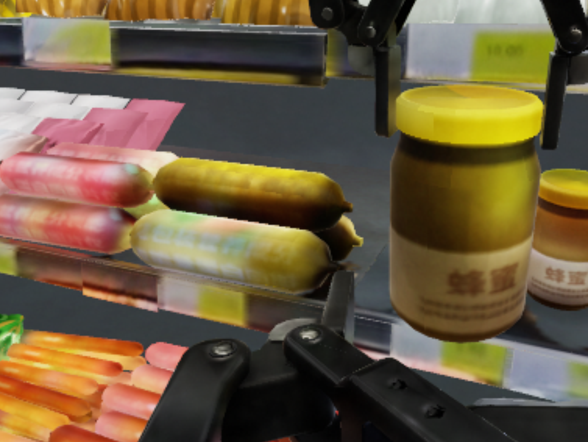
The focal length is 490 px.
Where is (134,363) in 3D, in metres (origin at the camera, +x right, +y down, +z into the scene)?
(-0.184, 0.172, 0.662)

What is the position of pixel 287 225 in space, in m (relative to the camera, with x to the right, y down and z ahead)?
(-0.001, 0.003, 0.452)

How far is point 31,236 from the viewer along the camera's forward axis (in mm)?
576

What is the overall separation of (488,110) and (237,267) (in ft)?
1.006

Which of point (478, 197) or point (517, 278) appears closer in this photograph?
point (478, 197)

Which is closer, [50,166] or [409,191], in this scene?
[409,191]

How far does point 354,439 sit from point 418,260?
12.8 cm

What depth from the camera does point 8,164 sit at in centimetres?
59.4

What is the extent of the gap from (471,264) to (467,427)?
0.435ft

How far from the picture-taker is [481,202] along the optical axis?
0.186 m

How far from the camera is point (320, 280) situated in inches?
17.07

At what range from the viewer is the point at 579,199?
345mm

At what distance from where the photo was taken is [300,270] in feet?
1.388

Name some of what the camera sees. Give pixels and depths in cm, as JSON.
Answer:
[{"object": "honey jar", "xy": [435, 175], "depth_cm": 19.0}]

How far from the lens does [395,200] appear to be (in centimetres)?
21.6

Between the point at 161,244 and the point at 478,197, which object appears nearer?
the point at 478,197

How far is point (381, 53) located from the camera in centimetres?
19.6

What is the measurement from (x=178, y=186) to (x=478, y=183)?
1.163ft
